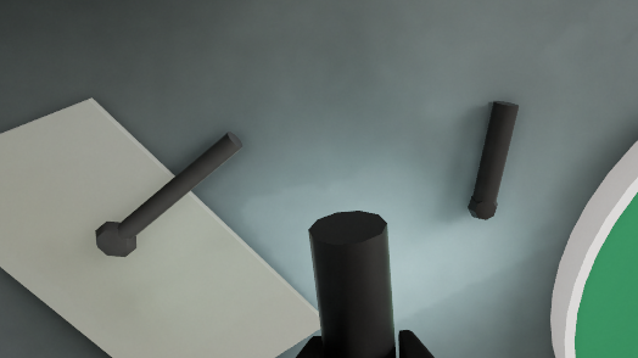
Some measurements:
Between the dark bolt at (487,168) and the board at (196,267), my fingertips are closest to the dark bolt.
